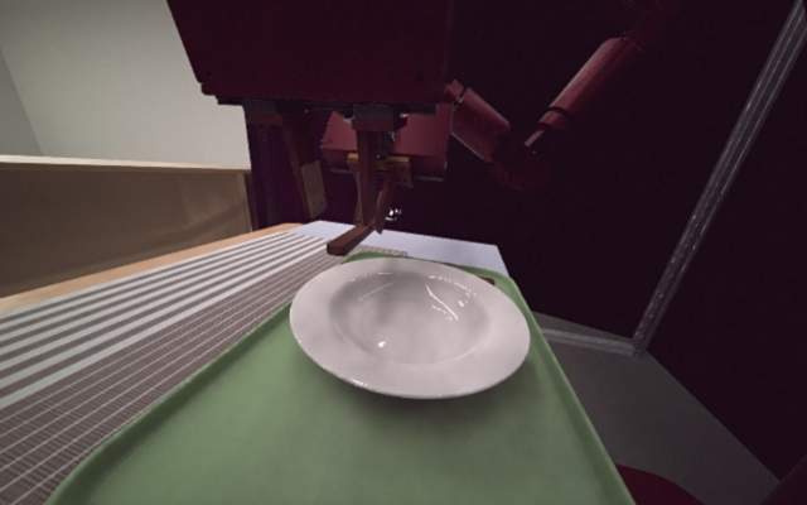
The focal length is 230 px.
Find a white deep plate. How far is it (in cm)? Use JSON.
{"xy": [367, 344], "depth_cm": 20.6}
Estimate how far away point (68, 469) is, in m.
0.120
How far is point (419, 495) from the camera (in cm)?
12.0
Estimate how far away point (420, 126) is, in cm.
25.8
